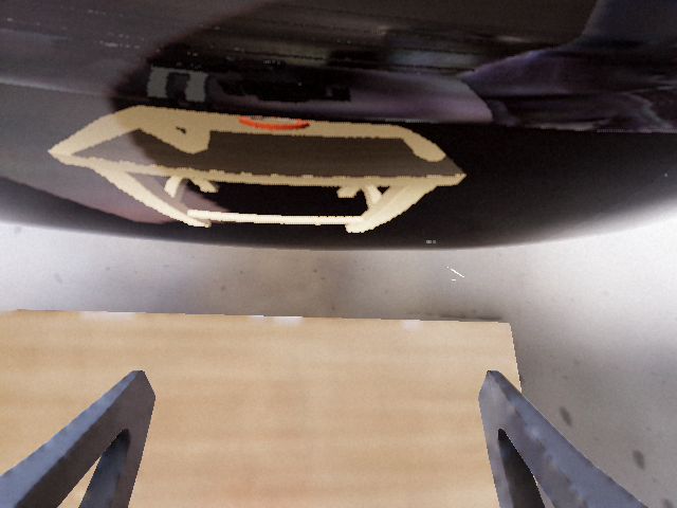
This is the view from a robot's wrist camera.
**What's the as-the-crow-flies distance from the surface at x=514, y=128 to the surface at x=639, y=374, in millimeters?**
896

**What depth does the camera see the surface at x=639, y=374 at, in millimeters?**
856

**the depth at the surface at x=331, y=204, in millimeters?**
290

**What distance is the surface at x=514, y=128 from the camera at, in millimeters?**
234

**What's the distance between the surface at x=509, y=170 and the surface at x=114, y=481, in millimeters?**
264

**Out of the surface at x=627, y=267 and the surface at x=509, y=170, which one is the farther away?**
surface at x=627, y=267

**When you look at this photo, can you tell me which of the two, the surface at x=148, y=184 or the surface at x=114, y=481, is positioned farther away from the camera that took it?**
surface at x=148, y=184

**How far do you reckon the surface at x=331, y=204 is from the surface at x=627, y=267, in millimeters?**
975

